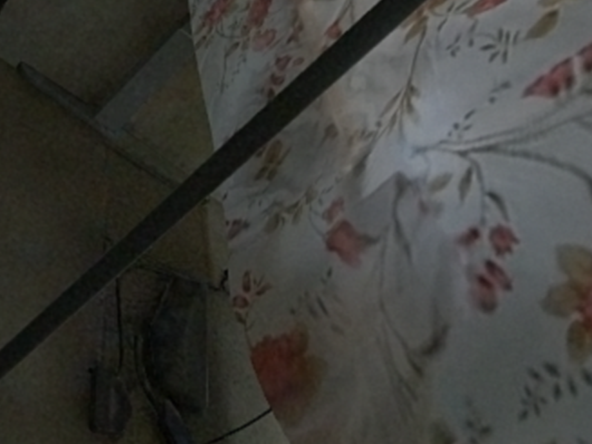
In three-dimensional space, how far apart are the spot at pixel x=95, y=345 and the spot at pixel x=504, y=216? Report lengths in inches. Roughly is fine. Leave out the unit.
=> 48
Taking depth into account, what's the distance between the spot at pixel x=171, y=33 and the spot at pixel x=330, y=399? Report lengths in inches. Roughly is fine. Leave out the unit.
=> 60
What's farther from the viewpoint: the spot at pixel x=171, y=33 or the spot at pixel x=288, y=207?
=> spot at pixel x=171, y=33
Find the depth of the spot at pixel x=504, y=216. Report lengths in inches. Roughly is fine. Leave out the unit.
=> 21
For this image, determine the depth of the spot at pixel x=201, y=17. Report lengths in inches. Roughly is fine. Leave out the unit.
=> 42
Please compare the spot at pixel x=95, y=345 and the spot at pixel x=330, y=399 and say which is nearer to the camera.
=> spot at pixel x=330, y=399
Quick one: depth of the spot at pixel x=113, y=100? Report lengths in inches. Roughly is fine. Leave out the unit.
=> 81
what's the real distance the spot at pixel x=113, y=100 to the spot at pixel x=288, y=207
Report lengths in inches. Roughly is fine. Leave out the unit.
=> 57
